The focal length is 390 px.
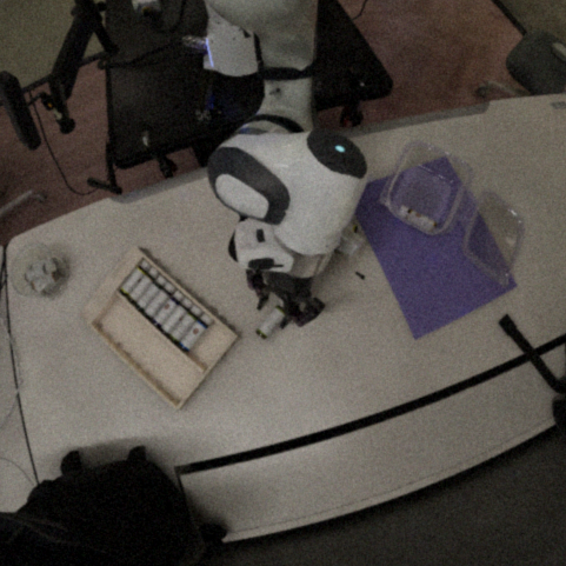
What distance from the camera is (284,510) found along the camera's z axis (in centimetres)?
62.6

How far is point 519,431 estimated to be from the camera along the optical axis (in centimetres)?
63.1

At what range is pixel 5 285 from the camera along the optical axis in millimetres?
768

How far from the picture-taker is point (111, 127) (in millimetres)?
829

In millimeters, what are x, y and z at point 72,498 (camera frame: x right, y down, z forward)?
(-348, 356, 505)

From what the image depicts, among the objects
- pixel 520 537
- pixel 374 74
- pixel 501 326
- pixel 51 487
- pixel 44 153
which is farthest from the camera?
pixel 44 153

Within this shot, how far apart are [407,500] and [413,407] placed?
202 mm

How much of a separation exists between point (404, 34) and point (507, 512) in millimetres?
2228

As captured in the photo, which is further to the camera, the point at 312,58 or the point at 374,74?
the point at 374,74

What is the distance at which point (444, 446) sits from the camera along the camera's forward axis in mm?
638

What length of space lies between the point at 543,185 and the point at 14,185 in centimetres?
228.0

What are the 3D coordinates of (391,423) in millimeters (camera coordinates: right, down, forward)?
(197, 255, 656)

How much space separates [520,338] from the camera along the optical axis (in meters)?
0.67

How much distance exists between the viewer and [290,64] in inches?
15.70

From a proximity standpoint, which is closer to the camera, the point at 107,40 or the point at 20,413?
the point at 20,413

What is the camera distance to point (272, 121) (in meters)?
0.44

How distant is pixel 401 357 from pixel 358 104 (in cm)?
57.1
